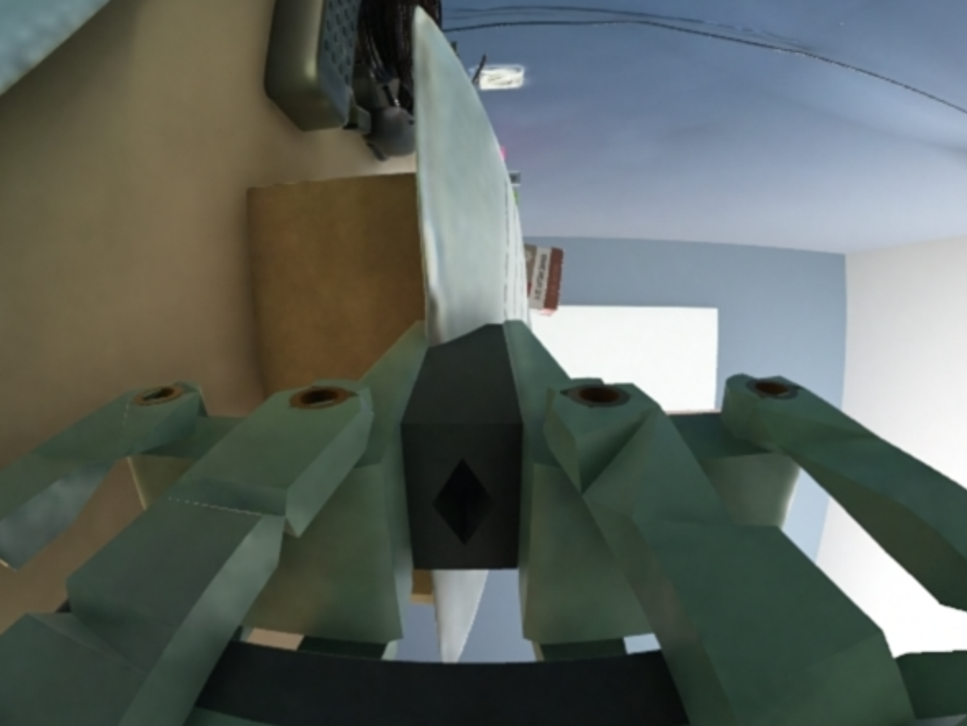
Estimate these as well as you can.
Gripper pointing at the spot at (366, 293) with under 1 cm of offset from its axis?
nope
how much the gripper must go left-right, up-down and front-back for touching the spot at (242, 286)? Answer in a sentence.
Move the gripper 7.5 cm to the left, 1.2 cm up and 5.0 cm forward.
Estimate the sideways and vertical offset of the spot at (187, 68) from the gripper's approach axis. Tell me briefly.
You'd move 7.8 cm to the left and 7.9 cm up.
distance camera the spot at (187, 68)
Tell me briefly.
Somewhere near 10.4 cm.
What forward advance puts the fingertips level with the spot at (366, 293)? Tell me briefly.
About 5.4 cm.
